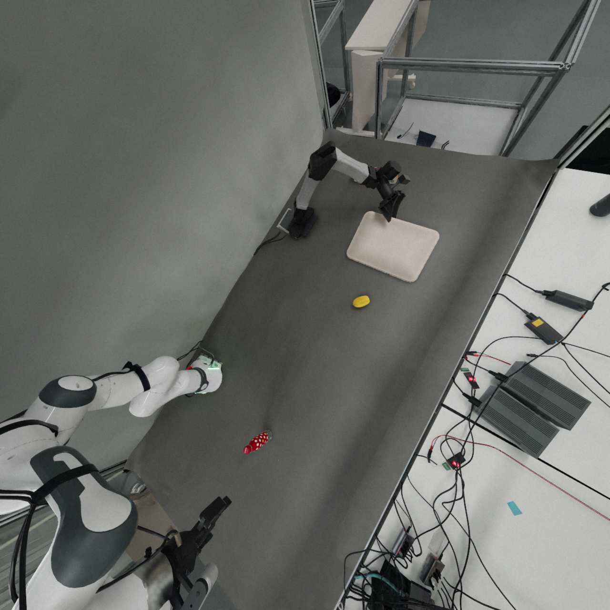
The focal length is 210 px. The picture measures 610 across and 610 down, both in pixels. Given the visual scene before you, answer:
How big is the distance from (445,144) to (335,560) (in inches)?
112.57

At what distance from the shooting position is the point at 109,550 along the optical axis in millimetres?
308

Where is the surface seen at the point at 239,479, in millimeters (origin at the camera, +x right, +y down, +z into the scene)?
(-320, 849, 1020)

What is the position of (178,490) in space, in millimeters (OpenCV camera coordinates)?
(-661, 968, 1093)

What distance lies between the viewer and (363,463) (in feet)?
2.925

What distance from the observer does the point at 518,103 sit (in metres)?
1.715

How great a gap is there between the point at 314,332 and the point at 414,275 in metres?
0.555

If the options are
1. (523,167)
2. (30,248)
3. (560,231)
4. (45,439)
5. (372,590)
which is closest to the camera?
(45,439)

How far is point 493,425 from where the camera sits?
76.8cm

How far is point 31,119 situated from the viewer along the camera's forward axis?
47.6 centimetres

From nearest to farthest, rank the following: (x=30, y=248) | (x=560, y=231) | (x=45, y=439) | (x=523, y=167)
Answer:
(x=45, y=439) < (x=30, y=248) < (x=560, y=231) < (x=523, y=167)

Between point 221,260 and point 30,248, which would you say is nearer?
point 30,248

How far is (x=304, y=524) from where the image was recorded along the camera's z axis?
0.899 meters

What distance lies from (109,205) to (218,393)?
0.959 m

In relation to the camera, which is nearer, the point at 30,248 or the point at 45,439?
the point at 45,439

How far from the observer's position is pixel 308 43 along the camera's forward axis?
38.35 inches

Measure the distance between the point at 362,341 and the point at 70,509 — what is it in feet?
3.121

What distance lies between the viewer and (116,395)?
70.0 cm

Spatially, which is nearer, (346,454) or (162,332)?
(346,454)

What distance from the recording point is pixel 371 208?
116.8 cm

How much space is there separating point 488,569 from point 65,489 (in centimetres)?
125.9

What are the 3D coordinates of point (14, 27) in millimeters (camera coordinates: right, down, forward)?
(-578, -550, 415)

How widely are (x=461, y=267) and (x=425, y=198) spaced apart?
1.349 feet
